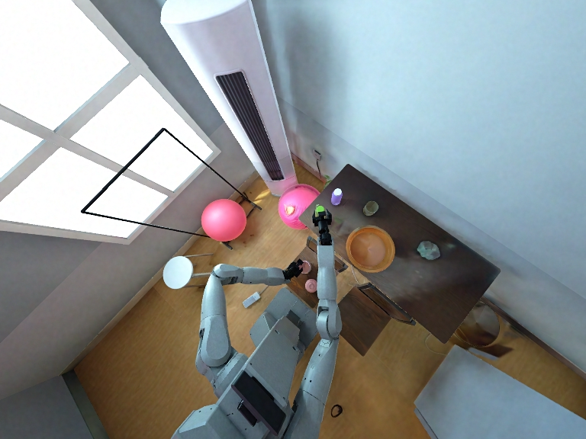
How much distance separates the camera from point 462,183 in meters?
0.954

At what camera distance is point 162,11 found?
697 millimetres

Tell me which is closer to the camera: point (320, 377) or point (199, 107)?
point (320, 377)

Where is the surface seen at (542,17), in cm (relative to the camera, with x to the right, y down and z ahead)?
(58.8, -47.8, 44.9)

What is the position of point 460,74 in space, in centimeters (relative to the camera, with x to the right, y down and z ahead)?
(55.8, -48.4, 63.4)

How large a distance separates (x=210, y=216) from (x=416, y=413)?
2.482 metres

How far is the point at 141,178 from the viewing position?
4.309 ft

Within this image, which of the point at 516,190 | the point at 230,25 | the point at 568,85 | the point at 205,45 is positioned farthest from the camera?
the point at 516,190

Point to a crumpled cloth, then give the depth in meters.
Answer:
(432, 250), 1.237 meters

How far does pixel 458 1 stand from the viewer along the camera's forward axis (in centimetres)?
52.0

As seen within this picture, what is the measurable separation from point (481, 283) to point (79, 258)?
107.72 inches

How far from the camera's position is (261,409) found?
523mm

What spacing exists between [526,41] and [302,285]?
5.356ft

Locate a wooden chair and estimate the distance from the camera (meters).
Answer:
(361, 324), 1.520 meters

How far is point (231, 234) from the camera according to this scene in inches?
77.63

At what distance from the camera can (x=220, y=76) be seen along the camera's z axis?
2.830 feet

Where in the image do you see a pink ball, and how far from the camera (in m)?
[217, 215], 1.878 m

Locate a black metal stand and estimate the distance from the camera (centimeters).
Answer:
[157,136], 103.4 centimeters

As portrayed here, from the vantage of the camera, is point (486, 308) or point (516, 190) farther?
point (486, 308)

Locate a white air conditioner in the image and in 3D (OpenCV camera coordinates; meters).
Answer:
[225,61], at (-0.284, -0.667, 0.802)

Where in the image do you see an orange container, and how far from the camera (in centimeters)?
(369, 244), 128.3 centimeters

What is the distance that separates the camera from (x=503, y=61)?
54.5cm

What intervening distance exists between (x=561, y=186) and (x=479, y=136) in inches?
12.37
